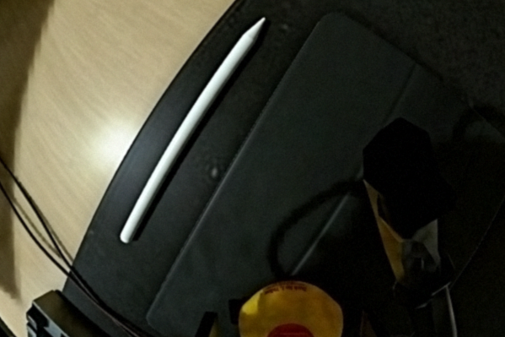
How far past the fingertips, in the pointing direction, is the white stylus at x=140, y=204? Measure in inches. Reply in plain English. Along where the gripper points, the separation between its tips and the white stylus at x=140, y=204 is 0.3 inches.
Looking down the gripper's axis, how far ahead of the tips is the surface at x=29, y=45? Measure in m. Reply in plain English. The approach-axis offset between the TCP and the surface at x=29, y=45 is 0.021 metres.
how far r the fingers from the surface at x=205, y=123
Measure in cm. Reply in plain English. The surface at x=205, y=123 is located 13.2 centimetres from the end effector's fingertips.
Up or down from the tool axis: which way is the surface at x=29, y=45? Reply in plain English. In the gripper's own frame, the vertical direction toward the surface at x=29, y=45 is up.
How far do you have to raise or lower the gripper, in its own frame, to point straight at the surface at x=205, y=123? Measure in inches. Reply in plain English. The up/down offset of the surface at x=205, y=123 from the tool axis, in the gripper frame, is 4.7 inches up.
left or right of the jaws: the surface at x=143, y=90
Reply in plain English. The lateral correction needed for the surface at x=143, y=90 is to the left.
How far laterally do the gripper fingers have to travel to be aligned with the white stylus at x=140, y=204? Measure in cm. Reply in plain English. The lateral shift required before the jaws line up with the white stylus at x=140, y=204 is 9.6 centimetres left.
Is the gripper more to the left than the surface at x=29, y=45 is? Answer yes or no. No.
